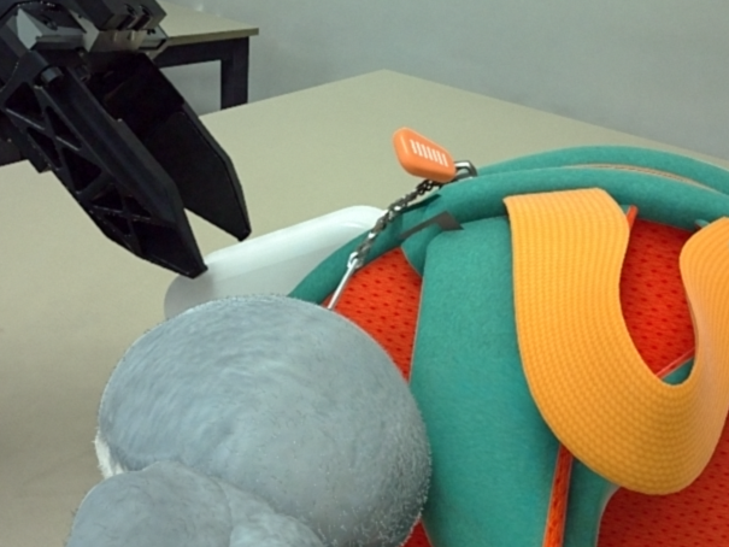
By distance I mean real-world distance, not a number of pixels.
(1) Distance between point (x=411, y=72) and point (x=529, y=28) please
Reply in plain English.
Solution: About 35.5 cm, straight-line.
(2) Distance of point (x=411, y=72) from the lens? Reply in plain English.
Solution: Depth: 173.1 cm.
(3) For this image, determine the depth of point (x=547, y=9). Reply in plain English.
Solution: Maybe 145.3 cm.
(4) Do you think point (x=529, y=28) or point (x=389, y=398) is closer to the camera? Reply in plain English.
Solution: Point (x=389, y=398) is closer to the camera.
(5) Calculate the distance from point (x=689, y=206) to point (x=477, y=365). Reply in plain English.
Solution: Somewhere around 6.6 cm.
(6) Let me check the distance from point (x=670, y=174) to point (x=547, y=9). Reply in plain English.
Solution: Close to 143.3 cm.
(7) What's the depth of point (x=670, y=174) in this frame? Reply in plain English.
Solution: The camera is 18.7 cm from point (x=670, y=174).
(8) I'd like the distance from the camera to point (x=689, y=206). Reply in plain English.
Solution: 15.6 cm from the camera.
